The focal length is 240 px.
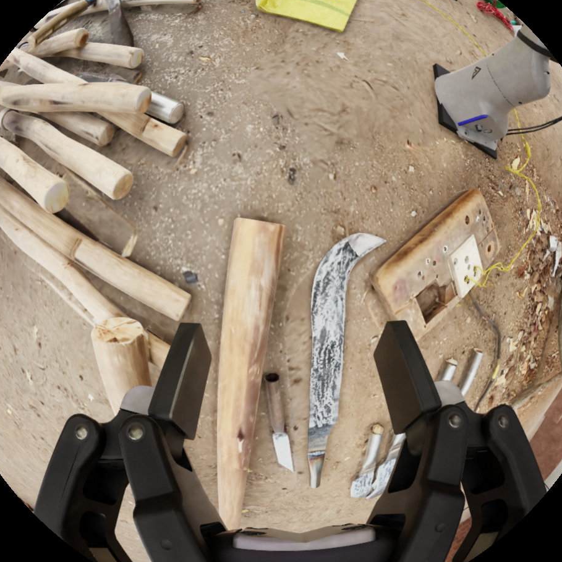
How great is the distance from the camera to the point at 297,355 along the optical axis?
0.385 metres

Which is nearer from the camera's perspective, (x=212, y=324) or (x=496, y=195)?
(x=212, y=324)

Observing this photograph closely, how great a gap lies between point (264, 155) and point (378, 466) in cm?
81.0

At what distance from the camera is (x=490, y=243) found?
342 mm

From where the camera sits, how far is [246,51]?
0.862 feet

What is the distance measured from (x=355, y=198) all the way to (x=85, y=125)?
0.426m

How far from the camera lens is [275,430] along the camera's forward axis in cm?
39.8

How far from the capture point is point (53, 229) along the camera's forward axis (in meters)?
0.232

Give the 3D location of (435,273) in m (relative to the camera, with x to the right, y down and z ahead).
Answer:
(0.256, -0.010, 0.339)

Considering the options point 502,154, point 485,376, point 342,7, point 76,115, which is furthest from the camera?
point 485,376

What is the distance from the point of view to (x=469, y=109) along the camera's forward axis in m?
0.265

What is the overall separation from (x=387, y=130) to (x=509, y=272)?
0.496m

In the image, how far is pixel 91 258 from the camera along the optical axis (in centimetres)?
25.3

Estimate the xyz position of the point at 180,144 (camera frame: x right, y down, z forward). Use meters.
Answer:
(-0.138, -0.186, 0.271)

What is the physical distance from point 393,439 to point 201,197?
2.199 ft

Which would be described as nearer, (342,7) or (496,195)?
(342,7)

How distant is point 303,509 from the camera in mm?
528
